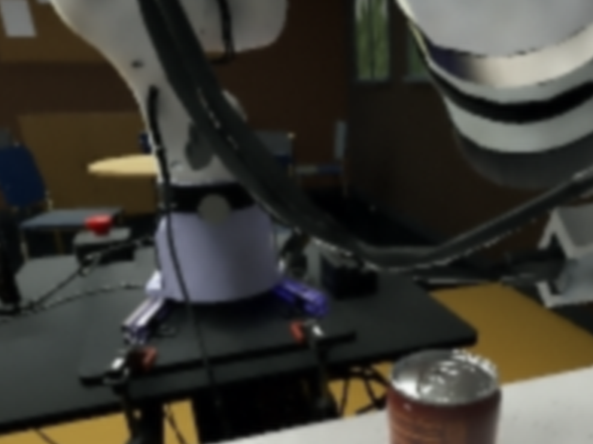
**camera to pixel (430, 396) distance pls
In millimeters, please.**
244mm

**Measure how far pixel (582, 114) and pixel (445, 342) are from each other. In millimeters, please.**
461mm

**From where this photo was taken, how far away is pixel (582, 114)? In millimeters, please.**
232mm

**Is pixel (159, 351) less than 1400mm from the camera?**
Yes

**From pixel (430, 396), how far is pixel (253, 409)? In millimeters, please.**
495mm

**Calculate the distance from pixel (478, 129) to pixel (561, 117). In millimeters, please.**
38mm

